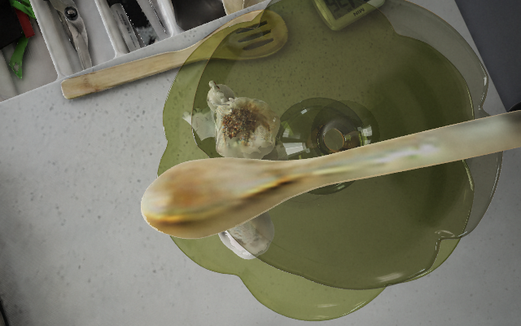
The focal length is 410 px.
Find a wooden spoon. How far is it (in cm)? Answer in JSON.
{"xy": [171, 196], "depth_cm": 25.6}
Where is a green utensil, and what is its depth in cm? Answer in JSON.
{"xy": [21, 46], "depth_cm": 66.0}
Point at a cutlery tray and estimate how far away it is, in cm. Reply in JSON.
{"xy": [172, 11], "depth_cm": 63.3}
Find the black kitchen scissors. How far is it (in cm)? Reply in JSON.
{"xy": [81, 45], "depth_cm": 65.8}
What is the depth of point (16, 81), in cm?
65.8
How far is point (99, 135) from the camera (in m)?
0.499
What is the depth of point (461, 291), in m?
0.498
